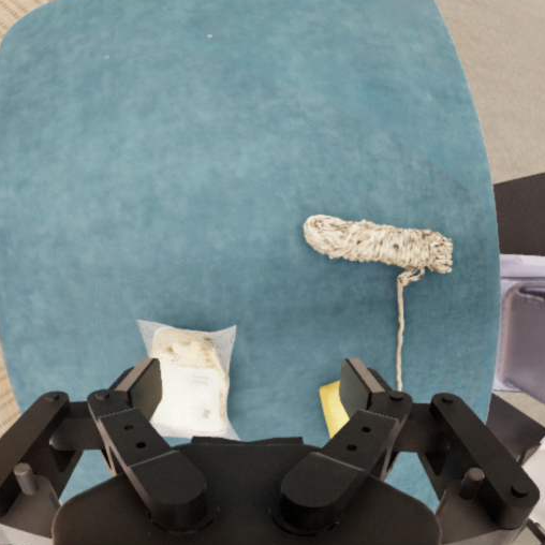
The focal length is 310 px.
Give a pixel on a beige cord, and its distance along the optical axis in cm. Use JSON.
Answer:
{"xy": [398, 284], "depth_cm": 32.2}

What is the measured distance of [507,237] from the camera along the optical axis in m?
0.477

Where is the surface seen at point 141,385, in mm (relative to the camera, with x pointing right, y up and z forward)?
(-51, -44, 109)

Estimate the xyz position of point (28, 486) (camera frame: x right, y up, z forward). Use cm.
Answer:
(-5.9, -5.2, 4.6)

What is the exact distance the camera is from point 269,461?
2.63 inches

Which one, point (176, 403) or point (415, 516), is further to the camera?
point (176, 403)

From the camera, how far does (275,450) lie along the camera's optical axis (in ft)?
0.235

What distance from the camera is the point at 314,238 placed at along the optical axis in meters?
0.299

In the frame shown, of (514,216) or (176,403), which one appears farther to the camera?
(514,216)

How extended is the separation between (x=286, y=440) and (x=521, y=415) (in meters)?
0.767

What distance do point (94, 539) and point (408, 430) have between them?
0.313 feet

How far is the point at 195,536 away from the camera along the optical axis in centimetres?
4.2

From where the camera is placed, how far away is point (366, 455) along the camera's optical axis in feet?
0.198

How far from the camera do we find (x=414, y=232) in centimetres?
30.2

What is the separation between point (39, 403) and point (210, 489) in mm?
68

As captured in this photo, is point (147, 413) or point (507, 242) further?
point (507, 242)

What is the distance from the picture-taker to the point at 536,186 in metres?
0.386
